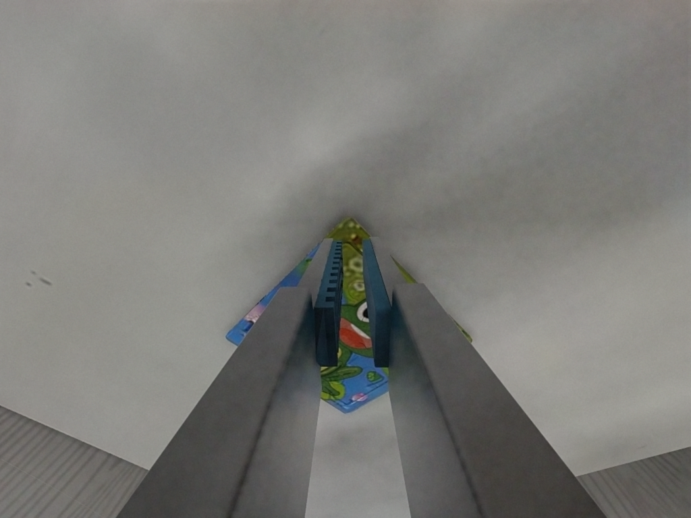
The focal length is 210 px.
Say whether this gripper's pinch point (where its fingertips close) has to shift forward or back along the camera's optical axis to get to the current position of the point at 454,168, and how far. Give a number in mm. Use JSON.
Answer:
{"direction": "forward", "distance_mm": 37}

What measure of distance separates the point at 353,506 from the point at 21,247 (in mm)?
491

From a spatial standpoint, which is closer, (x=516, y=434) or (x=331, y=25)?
(x=516, y=434)

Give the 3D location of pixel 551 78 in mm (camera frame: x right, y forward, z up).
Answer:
(105, 108, 92)

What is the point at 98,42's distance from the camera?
106mm

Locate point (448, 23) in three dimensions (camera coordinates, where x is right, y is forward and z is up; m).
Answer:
(0.049, 0.101, 0.112)

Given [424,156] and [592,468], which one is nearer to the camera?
[424,156]

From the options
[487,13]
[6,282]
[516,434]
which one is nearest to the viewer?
[516,434]

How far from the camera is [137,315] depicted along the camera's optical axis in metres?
0.178

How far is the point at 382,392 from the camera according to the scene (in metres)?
0.205

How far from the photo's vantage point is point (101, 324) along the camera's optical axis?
18.3 cm

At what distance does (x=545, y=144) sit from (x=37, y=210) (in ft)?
1.057

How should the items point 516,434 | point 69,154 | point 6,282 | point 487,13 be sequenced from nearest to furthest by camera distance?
1. point 516,434
2. point 487,13
3. point 69,154
4. point 6,282

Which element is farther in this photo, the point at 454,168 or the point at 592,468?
the point at 592,468

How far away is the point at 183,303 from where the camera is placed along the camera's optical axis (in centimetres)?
17.2

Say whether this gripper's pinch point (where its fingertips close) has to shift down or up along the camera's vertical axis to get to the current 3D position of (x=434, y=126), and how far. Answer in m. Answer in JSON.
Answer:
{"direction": "up", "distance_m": 0.073}

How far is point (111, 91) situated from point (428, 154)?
0.581ft

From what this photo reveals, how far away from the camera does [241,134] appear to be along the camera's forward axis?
12.1cm

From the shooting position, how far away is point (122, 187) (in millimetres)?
135

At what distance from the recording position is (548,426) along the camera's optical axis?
0.231m

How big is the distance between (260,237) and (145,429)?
0.296 metres

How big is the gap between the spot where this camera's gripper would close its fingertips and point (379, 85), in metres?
0.094

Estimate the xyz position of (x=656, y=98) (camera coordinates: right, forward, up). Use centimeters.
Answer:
(16.3, 11.1, 8.4)

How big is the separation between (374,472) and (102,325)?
13.76 inches

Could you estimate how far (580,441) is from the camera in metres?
0.242

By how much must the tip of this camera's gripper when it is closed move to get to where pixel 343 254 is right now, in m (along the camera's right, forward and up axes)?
(-0.004, 0.056, 0.002)

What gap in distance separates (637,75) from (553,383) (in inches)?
9.38
